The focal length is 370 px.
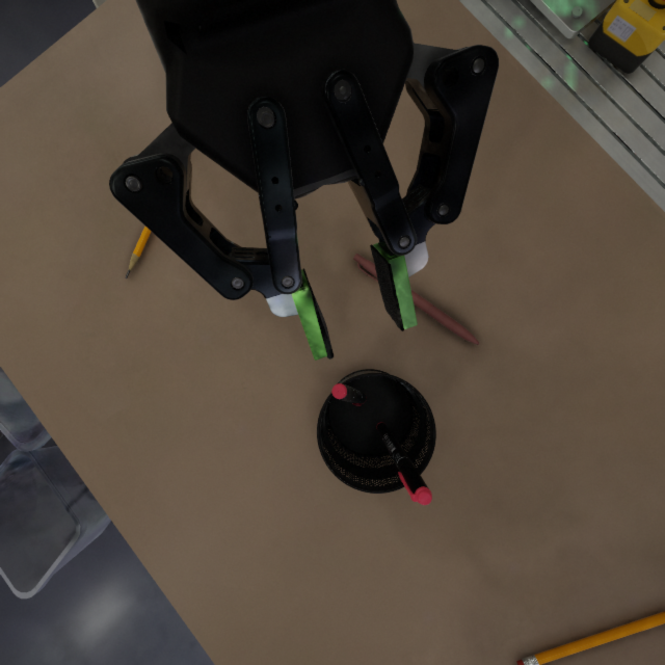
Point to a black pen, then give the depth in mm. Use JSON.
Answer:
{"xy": [388, 434], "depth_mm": 315}

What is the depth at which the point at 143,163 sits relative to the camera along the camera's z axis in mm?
119

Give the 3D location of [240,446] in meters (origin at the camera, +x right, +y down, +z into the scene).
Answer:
(-0.089, 0.110, 0.362)

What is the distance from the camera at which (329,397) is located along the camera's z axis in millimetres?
263

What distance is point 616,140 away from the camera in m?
0.50

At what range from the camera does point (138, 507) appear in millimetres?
363

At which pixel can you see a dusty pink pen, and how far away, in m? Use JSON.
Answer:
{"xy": [420, 301], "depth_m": 0.353}

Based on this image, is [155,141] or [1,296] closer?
[155,141]

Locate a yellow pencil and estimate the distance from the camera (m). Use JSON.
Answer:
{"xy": [593, 638], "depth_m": 0.329}

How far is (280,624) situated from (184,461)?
0.17 meters

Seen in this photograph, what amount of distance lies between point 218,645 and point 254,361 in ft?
0.88

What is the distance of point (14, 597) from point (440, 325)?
171.9cm

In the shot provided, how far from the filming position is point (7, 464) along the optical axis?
3.333 feet

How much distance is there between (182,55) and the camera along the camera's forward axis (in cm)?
11.0

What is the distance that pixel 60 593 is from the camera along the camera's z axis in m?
1.25

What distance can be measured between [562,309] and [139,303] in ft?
1.36

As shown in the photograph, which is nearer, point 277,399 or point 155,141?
point 155,141

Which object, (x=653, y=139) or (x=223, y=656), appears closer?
(x=223, y=656)

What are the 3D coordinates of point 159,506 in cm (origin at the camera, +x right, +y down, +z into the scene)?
(-16.7, 16.8, 36.2)

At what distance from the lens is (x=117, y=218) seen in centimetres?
38.6
